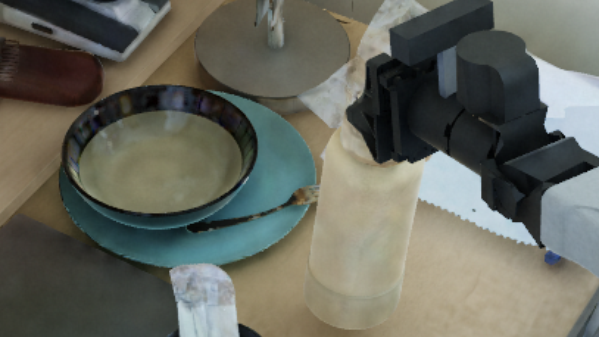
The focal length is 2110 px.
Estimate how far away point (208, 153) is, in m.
2.217
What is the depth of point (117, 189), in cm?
217.2
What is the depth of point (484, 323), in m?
2.086
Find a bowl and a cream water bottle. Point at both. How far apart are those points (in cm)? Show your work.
Bowl: at (172, 175), depth ≈ 219.8 cm
Cream water bottle: at (373, 203), depth ≈ 189.8 cm
Offset in the image plane ≈ 22.1 cm
Depth offset = 219.8 - 189.8 = 30.0 cm
Straight-line distance = sqrt(offset in the image plane^2 + depth offset^2) = sqrt(22.1^2 + 30.0^2) = 37.3 cm
